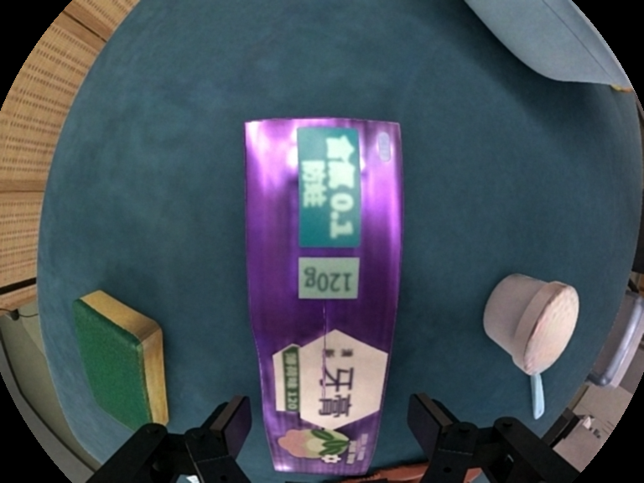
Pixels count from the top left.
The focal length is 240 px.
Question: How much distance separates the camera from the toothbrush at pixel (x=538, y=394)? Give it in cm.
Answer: Approx. 13.3 centimeters.

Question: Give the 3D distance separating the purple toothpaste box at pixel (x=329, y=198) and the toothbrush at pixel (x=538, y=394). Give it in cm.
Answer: Approx. 27.9 centimeters.

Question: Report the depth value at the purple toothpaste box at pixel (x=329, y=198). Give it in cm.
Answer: Approx. 7.7 centimeters.

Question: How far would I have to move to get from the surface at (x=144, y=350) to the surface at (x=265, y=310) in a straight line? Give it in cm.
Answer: Approx. 9.6 centimeters.

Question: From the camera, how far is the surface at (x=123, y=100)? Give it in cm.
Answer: Approx. 10.5 centimeters.

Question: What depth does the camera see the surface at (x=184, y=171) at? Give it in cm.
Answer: Approx. 11.3 centimeters.

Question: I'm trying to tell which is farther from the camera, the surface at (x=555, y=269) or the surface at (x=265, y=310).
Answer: The surface at (x=555, y=269).

